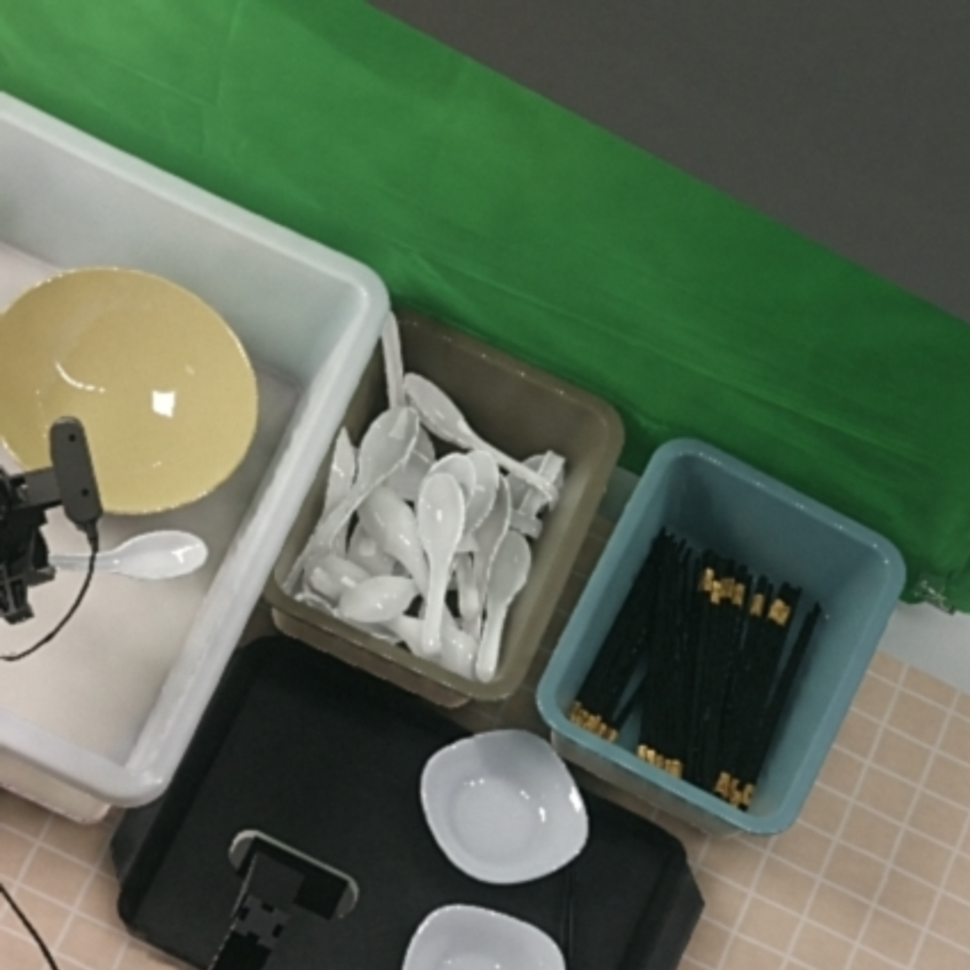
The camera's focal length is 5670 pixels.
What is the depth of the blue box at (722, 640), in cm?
476.6
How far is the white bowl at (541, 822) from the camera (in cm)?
463.9
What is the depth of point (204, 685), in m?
4.244
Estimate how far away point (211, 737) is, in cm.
437.7
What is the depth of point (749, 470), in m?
4.548
